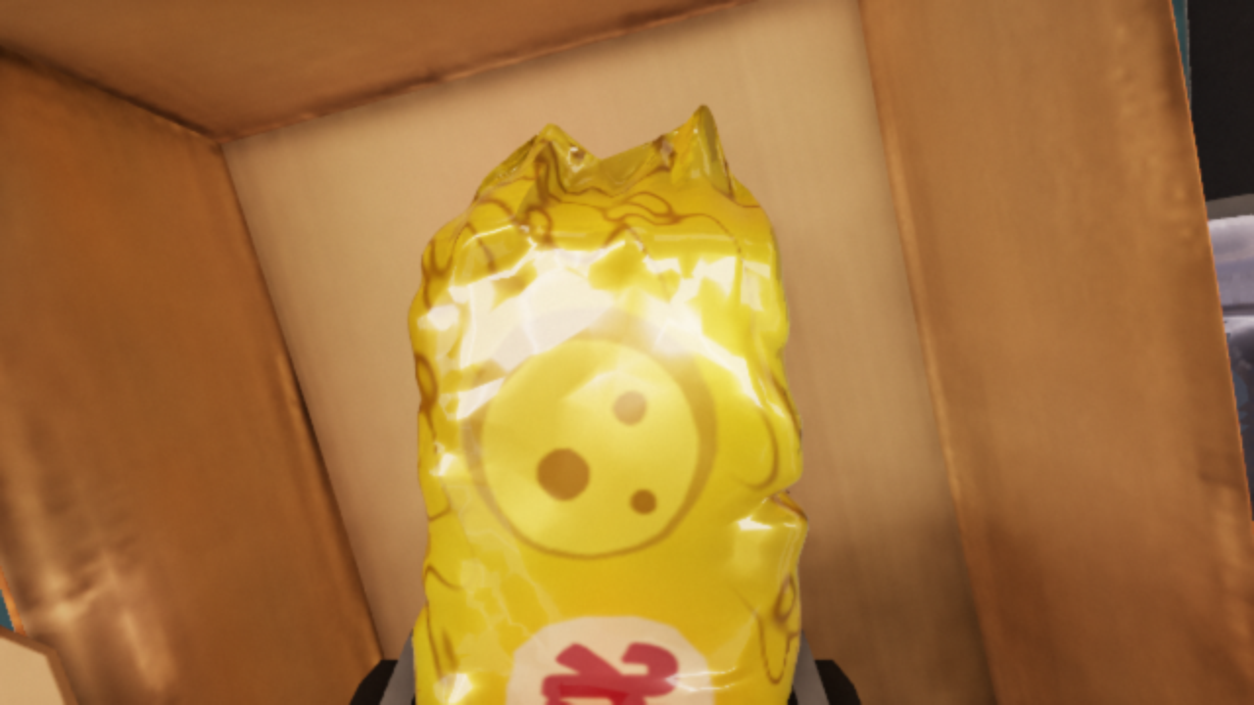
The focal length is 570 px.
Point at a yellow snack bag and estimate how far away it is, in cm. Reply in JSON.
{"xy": [631, 369], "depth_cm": 8.5}
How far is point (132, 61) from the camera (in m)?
0.163
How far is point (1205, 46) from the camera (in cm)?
24.5
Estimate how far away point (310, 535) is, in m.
0.213
